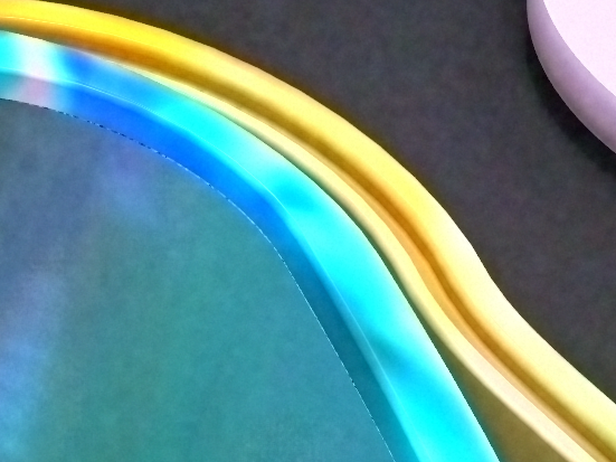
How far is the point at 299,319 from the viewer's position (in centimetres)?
38.5

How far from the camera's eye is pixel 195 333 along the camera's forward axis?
1.307 feet

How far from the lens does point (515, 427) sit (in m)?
0.380

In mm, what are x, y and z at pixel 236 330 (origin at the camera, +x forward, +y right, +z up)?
(394, -7, -10)

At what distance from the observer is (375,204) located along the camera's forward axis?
40.1cm

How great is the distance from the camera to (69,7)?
410 millimetres

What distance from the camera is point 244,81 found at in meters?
0.407

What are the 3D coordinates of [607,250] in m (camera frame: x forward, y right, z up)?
(0.613, 0.048, -0.003)

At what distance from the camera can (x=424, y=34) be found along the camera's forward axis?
644 mm

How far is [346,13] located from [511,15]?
1.23 inches

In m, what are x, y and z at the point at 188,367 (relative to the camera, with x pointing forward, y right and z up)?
(0.400, -0.012, -0.014)

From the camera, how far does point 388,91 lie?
0.629 m

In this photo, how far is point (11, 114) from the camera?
39.6 centimetres
